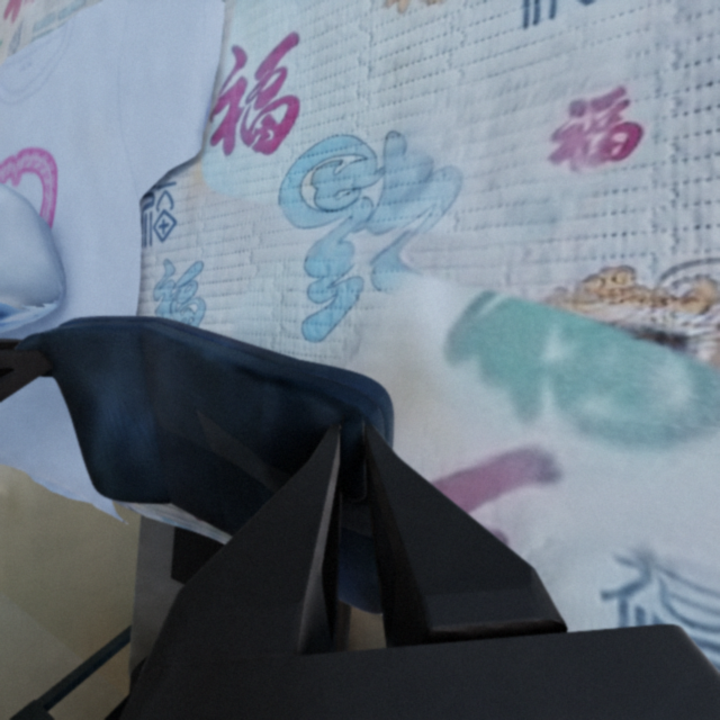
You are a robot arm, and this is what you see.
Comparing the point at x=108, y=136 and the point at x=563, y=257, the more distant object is the point at x=108, y=136.
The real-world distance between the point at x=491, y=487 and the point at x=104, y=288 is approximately 42.5 centimetres.
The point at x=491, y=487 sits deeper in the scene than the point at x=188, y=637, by 13.0 centimetres.
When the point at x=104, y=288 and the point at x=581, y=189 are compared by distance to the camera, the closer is the point at x=581, y=189.
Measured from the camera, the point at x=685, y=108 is 13.5 centimetres away.
